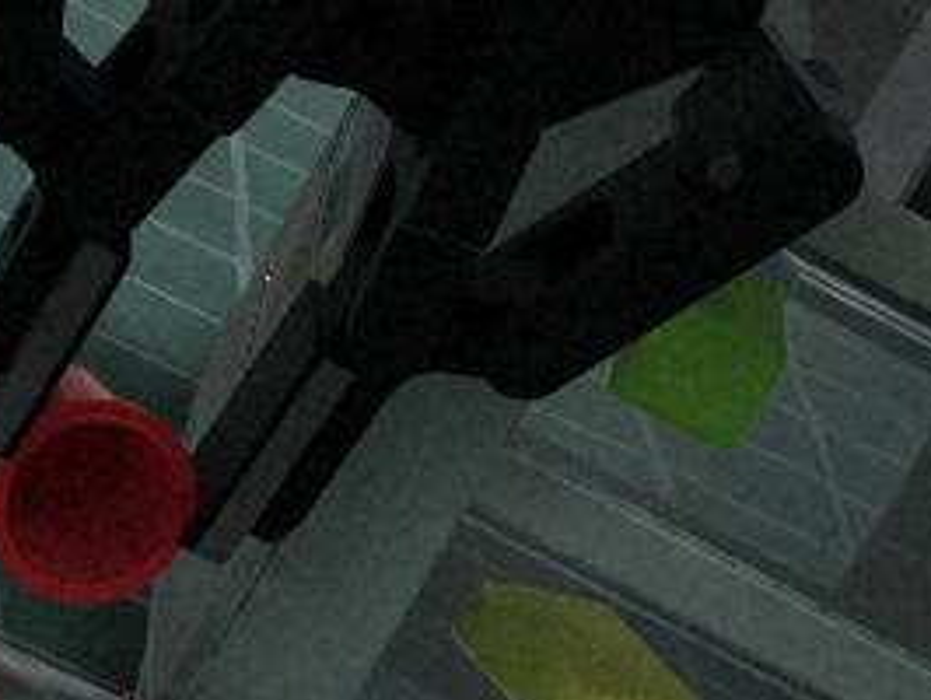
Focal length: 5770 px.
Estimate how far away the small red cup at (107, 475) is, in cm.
79.8
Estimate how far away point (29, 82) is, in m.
0.765
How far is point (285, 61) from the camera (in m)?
0.758
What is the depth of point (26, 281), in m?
0.786
